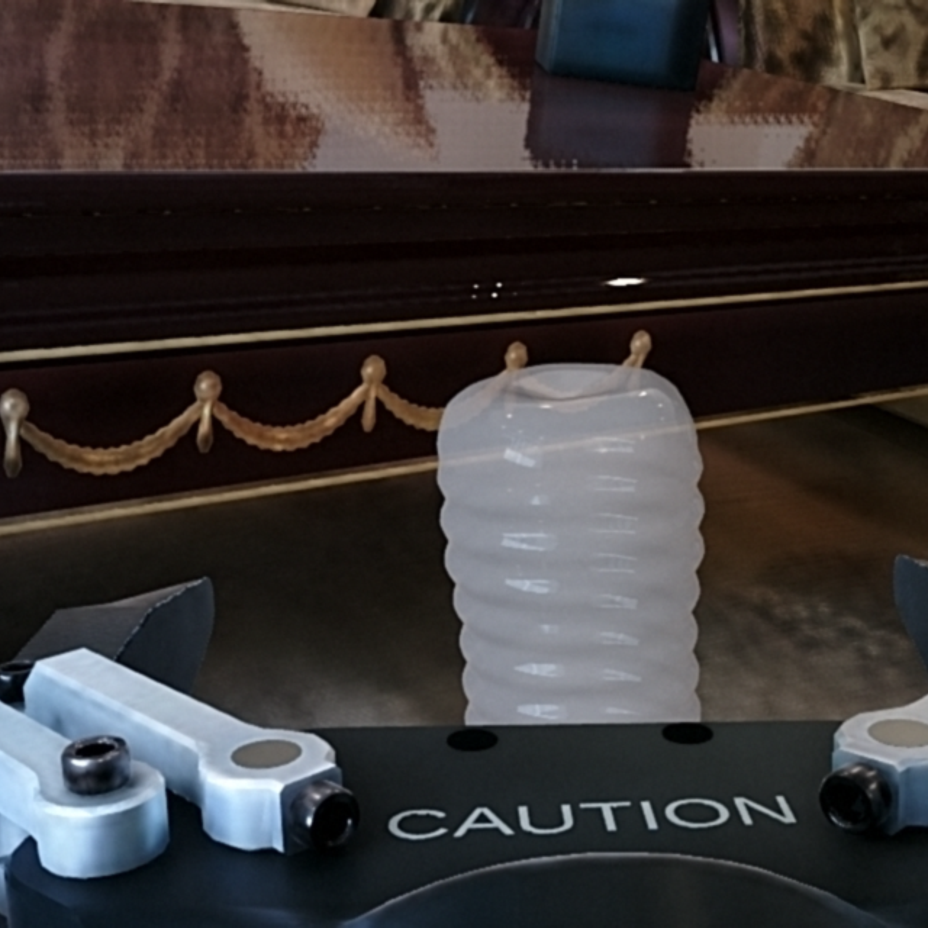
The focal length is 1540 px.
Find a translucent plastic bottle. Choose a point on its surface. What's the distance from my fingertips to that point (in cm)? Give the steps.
Where the fingertips would meet: at (551, 565), depth ≈ 23.8 cm
Translucent plastic bottle: at (585, 638), depth ≈ 31.0 cm
Forward = object depth − fingertip depth = 31.0 − 23.8 = 7.2 cm
Right of the fingertips ≈ 0.8 cm
Down from the fingertips ≈ 1.9 cm
Straight-line distance = √(forward² + right² + down²) = √(7.2² + 0.8² + 1.9²) = 7.5 cm
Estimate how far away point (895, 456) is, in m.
2.161
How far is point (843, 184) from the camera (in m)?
1.096
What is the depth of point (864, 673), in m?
1.502
